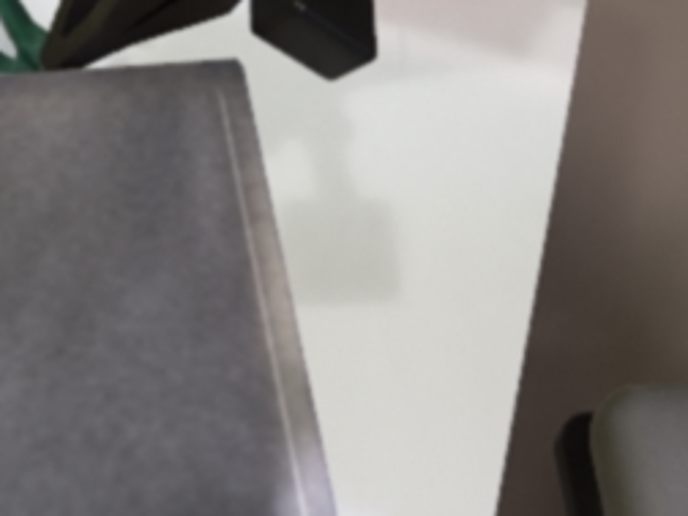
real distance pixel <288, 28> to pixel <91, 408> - 13.7 cm
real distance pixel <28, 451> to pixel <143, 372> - 4.3 cm
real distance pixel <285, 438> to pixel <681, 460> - 78.6 cm
